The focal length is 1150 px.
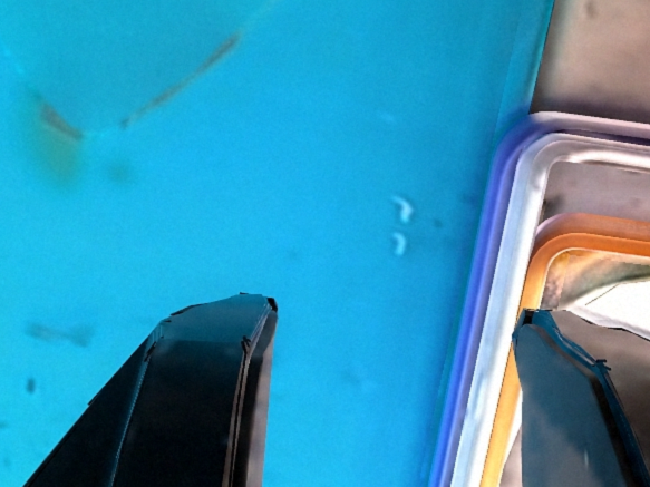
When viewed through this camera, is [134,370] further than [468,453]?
No

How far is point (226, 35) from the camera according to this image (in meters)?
0.142

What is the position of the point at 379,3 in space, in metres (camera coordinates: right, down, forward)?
(0.007, -0.029, 0.140)

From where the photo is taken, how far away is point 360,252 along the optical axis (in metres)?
0.151

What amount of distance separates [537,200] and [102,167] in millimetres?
55

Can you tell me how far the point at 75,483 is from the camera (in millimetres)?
74

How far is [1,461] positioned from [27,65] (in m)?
0.056

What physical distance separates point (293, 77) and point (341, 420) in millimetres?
48

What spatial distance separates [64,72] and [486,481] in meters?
0.074

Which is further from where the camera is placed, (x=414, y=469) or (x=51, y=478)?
(x=414, y=469)

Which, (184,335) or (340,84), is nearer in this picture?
(184,335)

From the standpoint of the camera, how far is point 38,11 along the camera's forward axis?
0.465 feet

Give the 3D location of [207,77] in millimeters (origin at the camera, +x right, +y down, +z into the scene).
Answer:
(-15, -21, 144)

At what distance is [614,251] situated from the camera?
0.444 ft

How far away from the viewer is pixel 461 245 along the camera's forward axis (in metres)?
0.150

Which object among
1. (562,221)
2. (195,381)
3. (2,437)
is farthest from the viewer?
(2,437)

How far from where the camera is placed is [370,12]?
0.462ft

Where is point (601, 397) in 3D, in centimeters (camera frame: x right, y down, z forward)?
(1.8, 1.0, 7.6)

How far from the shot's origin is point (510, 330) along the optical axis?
13.9 cm

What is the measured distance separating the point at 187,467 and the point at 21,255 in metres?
0.093

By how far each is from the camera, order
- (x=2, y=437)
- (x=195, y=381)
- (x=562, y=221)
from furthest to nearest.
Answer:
(x=2, y=437)
(x=562, y=221)
(x=195, y=381)

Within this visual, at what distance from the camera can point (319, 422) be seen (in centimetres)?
15.9

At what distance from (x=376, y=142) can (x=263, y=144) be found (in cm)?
1.4
